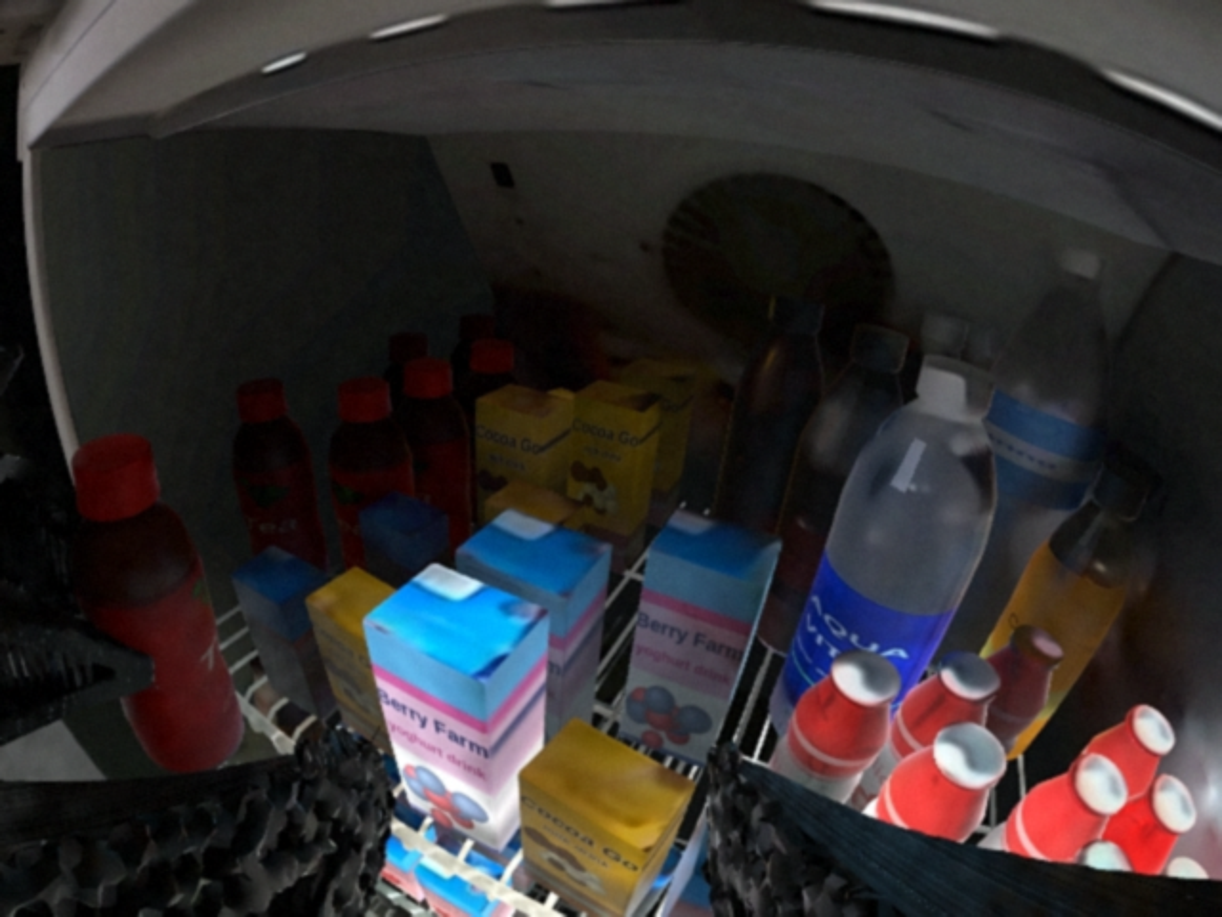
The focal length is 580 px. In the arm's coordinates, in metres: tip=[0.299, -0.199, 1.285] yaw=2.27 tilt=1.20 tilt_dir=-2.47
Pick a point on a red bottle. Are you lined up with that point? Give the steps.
Red bottle: pixel (170, 606)
Where the gripper would land if it went straight down: below the picture
Offset right in the picture: about -0.127 m
Offset up in the picture: about 0.064 m
Picture right, in the arm's axes = (cos(yaw), sin(yaw)) = (cos(2.27), sin(2.27)) = (-0.644, 0.765)
Picture up, in the arm's axes = (-sin(yaw), cos(yaw)) = (-0.765, -0.644)
Move = offset right * picture right + offset up * picture up = -0.127 * (-0.644, 0.765) + 0.064 * (-0.765, -0.644) = (0.033, -0.138) m
Target = tip + move = (0.299, -0.199) + (0.033, -0.138) = (0.332, -0.337) m
Distance to move = sqrt(0.033^2 + (-0.138)^2) = 0.142 m
Lined up (within 0.02 m)? 0.142 >= 0.02, so no
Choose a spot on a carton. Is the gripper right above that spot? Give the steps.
Carton: pixel (678, 669)
Where the gripper would land if it went straight down: below the picture
Offset right in the picture: about 0.047 m
Offset up in the picture: about 0.126 m
Picture right, in the arm's axes = (cos(yaw), sin(yaw)) = (cos(2.27), sin(2.27)) = (-0.644, 0.765)
Picture up, in the arm's axes = (-sin(yaw), cos(yaw)) = (-0.765, -0.644)
Move = offset right * picture right + offset up * picture up = 0.047 * (-0.644, 0.765) + 0.126 * (-0.765, -0.644) = (-0.127, -0.045) m
Target = tip + move = (0.299, -0.199) + (-0.127, -0.045) = (0.172, -0.244) m
Distance to move = sqrt((-0.127)^2 + (-0.045)^2) = 0.135 m
Lined up (within 0.02 m)? 0.135 >= 0.02, so no
